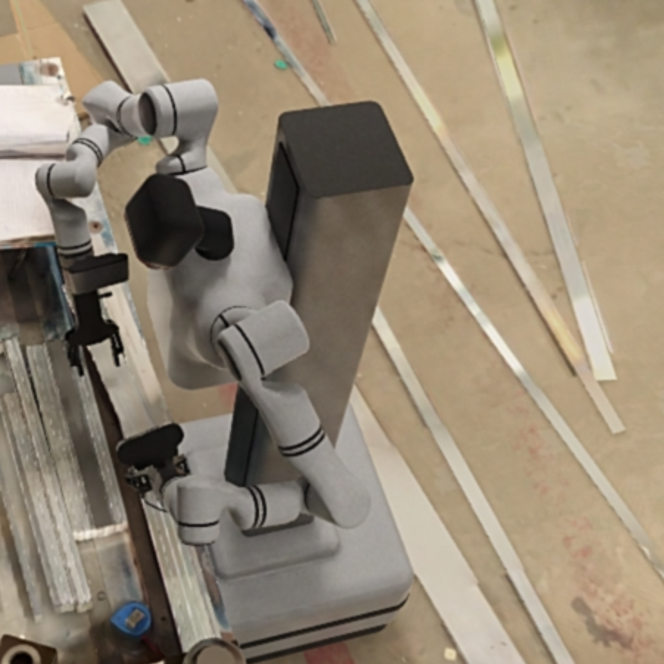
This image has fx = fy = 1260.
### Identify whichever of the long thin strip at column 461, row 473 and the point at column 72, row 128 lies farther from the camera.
The long thin strip at column 461, row 473

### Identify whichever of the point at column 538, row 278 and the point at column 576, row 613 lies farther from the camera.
The point at column 538, row 278

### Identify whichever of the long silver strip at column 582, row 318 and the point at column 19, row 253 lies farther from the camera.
The long silver strip at column 582, row 318

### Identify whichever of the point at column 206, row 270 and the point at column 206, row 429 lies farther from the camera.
The point at column 206, row 429

